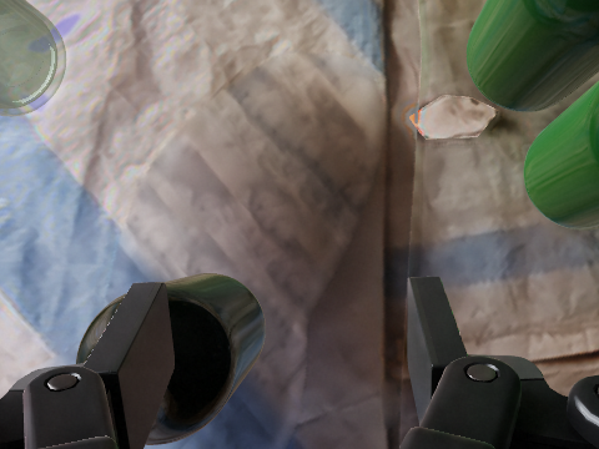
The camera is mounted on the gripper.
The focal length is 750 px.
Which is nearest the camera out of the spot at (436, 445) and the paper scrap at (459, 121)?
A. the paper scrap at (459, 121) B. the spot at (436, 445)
B
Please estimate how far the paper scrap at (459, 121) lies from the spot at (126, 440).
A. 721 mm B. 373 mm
B
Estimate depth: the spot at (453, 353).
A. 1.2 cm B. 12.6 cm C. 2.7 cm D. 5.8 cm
B
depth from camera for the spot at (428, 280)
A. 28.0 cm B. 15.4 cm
B
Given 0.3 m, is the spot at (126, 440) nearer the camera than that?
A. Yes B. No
A
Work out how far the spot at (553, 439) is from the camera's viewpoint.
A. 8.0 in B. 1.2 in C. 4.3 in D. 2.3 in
C
